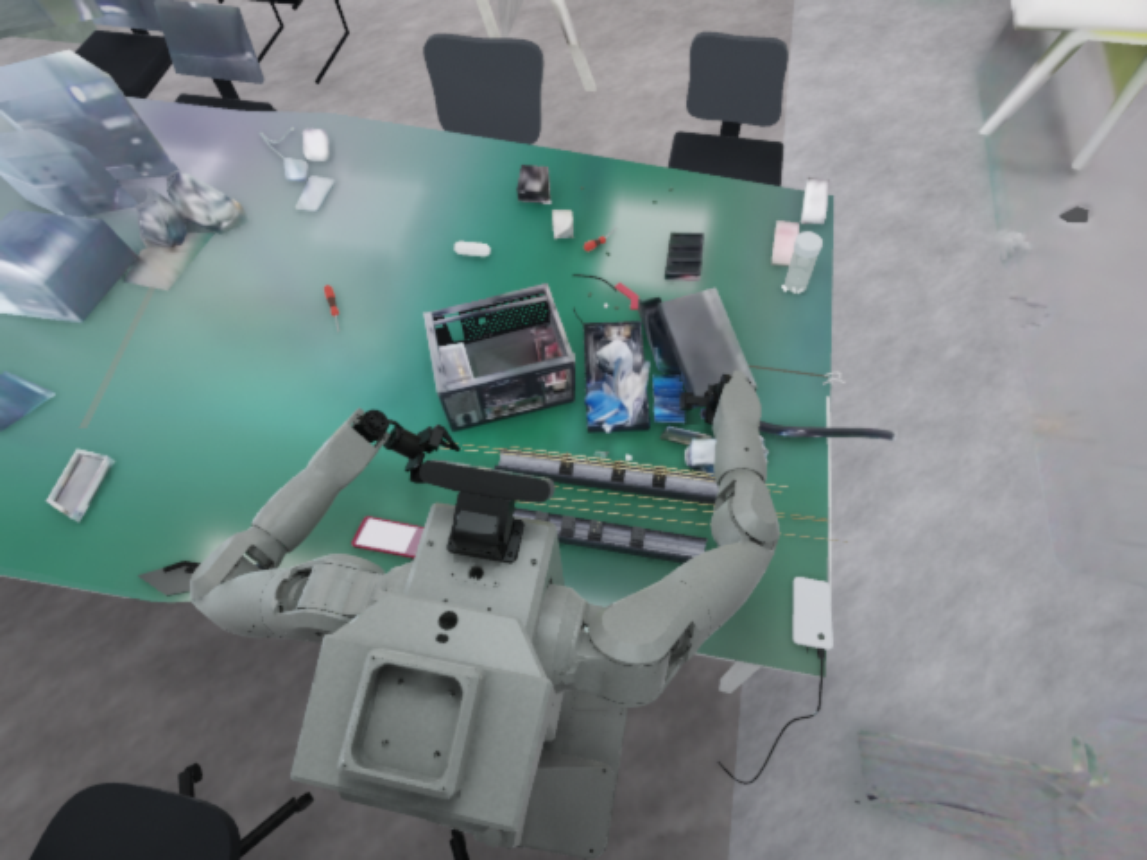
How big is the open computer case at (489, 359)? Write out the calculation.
True size ≈ 35.5 cm
Endpoints: (433, 374), (567, 340)
Apparent size = √((567 - 433)² + (374 - 340)²) = 138 px
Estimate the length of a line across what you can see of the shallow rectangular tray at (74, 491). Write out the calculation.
True size ≈ 16.8 cm
Endpoints: (62, 512), (96, 453)
Apparent size = √((96 - 62)² + (512 - 453)²) = 68 px
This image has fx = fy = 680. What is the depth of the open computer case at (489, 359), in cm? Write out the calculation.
Distance from the camera = focal length × true size / apparent size = 680 × 35.5 / 138 = 174.9 cm
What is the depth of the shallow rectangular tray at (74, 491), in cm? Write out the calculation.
Distance from the camera = focal length × true size / apparent size = 680 × 16.8 / 68 = 168.0 cm
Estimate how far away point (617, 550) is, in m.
1.648
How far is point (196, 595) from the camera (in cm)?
125.6
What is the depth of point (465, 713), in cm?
71.5
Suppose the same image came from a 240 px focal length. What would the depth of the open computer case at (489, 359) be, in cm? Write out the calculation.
Distance from the camera = focal length × true size / apparent size = 240 × 35.5 / 138 = 61.7 cm
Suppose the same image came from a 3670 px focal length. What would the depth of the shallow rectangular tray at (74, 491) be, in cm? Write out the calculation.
Distance from the camera = focal length × true size / apparent size = 3670 × 16.8 / 68 = 906.7 cm
